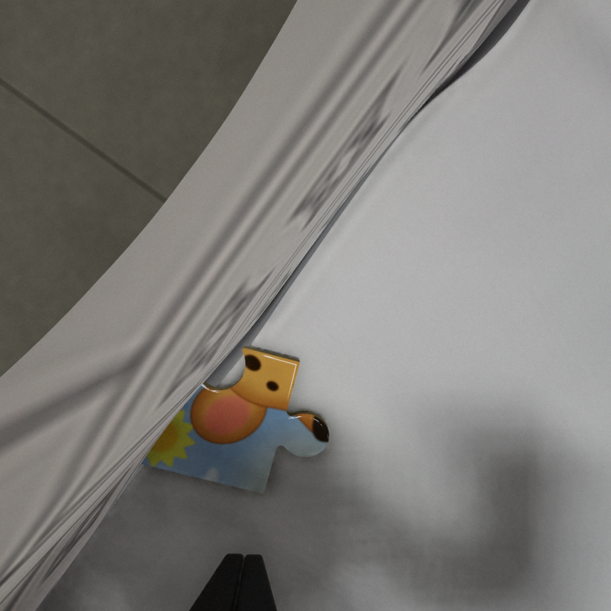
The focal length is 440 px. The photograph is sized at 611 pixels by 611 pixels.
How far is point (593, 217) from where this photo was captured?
0.118 meters

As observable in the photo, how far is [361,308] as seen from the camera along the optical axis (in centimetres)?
12.1

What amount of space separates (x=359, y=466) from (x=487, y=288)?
0.063 m

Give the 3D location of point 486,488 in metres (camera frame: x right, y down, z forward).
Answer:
(0.054, 0.054, 0.130)

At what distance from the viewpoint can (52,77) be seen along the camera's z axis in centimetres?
79.9

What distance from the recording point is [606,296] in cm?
12.1

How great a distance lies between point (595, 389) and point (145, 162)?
84.9 centimetres

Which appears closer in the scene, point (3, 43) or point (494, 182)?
point (494, 182)

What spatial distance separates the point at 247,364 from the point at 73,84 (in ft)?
2.949

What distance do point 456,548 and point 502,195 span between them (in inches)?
4.10

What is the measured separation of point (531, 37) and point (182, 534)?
0.167 m

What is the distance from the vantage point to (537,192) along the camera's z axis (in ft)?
0.383

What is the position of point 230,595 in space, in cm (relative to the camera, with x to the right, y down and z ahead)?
(-1.5, 5.7, 8.7)

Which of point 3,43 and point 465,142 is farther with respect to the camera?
point 3,43

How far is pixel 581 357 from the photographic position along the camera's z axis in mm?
124

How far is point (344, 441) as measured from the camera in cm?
12.8

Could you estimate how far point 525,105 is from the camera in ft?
0.371

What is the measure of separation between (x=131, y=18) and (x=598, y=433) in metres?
0.944

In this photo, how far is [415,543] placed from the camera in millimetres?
133

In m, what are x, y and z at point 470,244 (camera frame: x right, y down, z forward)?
(0.045, -0.016, 0.119)

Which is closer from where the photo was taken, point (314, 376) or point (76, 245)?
point (314, 376)
